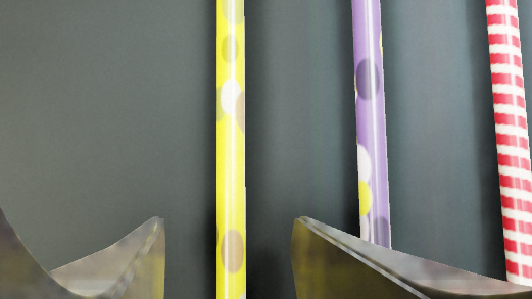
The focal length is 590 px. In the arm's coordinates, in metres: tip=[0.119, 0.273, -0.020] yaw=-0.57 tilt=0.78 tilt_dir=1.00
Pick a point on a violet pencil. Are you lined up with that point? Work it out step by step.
Violet pencil: at (371, 119)
Spot straight below the gripper: (226, 229)
Error right in the image ≈ 0.035 m
Error up in the image ≈ 0.026 m
Image right, in the arm's axes = (cos(yaw), sin(yaw)) = (cos(-0.57), sin(-0.57)) = (0.842, -0.540)
Image up, in the arm's axes = (-sin(yaw), cos(yaw)) = (0.540, 0.842)
Move = error right × image right + error up × image up = 0.035 × (0.842, -0.540) + 0.026 × (0.540, 0.842) = (0.044, 0.003) m
Target = tip + move = (0.119, 0.273) + (0.044, 0.003) = (0.163, 0.276) m
Length of the move = √(0.044² + 0.003²) = 0.044 m
Lined up (within 0.02 m)? 0.044 ≥ 0.02, so no
